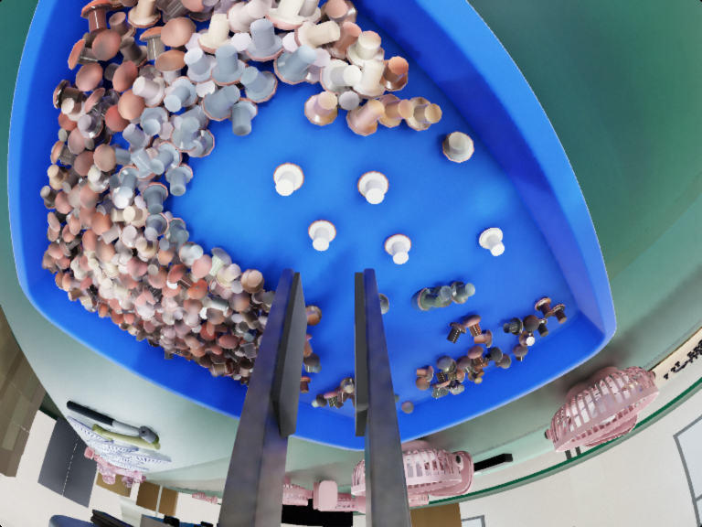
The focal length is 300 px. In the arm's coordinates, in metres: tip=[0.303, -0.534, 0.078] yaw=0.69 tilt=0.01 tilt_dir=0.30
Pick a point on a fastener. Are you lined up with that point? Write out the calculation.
Fastener: at (324, 235)
Spot straight below the gripper: (332, 249)
Gap right in the image ≈ -0.003 m
Gap up in the image ≈ 0.015 m
Image right, in the arm's axes = (cos(yaw), sin(yaw)) = (cos(0.69), sin(0.69)) = (0.771, 0.637)
Image up, in the arm's axes = (-sin(yaw), cos(yaw)) = (-0.637, 0.771)
Move = gap right × image right + gap up × image up = -0.003 × (0.771, 0.637) + 0.015 × (-0.637, 0.771) = (-0.012, 0.010) m
New position = tip + move = (0.303, -0.534) + (-0.012, 0.010) = (0.291, -0.524) m
Length of the move = √((-0.012)² + 0.010²) = 0.016 m
Lined up (within 0.02 m)? 0.016 < 0.02, so yes
